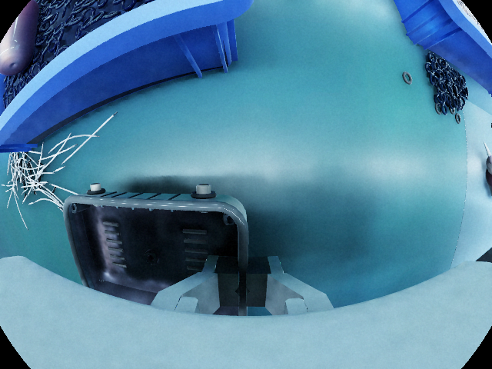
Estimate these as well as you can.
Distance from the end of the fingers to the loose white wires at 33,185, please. Around 21.9 cm, I'd say.
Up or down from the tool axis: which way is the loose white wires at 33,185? It's up.
